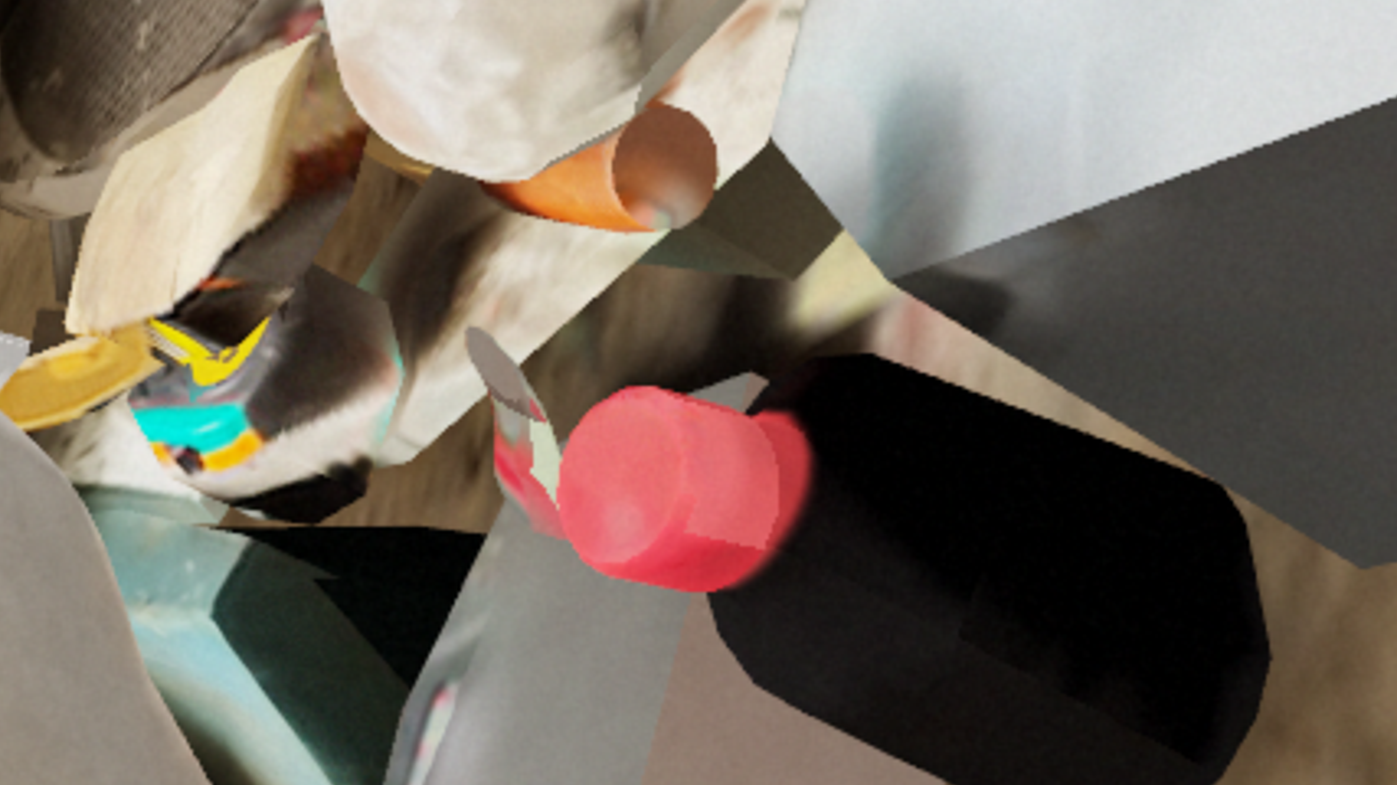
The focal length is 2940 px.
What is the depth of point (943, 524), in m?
0.623
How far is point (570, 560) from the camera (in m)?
0.742
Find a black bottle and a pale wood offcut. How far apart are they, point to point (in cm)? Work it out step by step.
Black bottle: at (1087, 632), depth ≈ 64.2 cm
Pale wood offcut: at (158, 276), depth ≈ 76.4 cm
Gap in the image plane ≈ 24.2 cm
Depth gap = 76.4 − 64.2 = 12.2 cm
Total distance = √(gap in the image plane² + depth gap²) = √(24.2² + 12.2²) = 27.1 cm
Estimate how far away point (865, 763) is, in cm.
73.3
